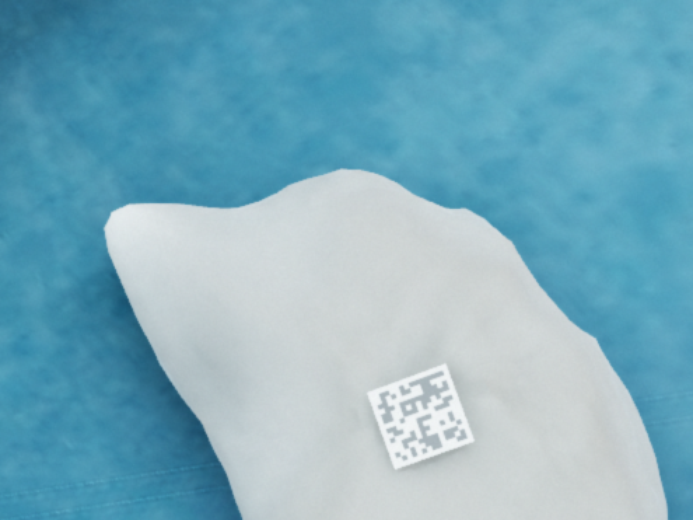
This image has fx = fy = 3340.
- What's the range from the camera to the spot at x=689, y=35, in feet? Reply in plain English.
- About 4.5 ft.
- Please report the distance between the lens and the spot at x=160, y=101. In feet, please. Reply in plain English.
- I'd estimate 4.5 ft.
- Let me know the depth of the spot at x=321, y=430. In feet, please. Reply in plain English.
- Estimated at 4.1 ft.
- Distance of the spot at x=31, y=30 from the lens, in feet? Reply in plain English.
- I'd estimate 4.6 ft.
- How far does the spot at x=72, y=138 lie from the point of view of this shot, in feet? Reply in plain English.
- 4.5 ft.
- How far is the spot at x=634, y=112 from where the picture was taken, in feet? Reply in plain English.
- The spot at x=634, y=112 sits about 4.5 ft away.
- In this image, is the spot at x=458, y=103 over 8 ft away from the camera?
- No
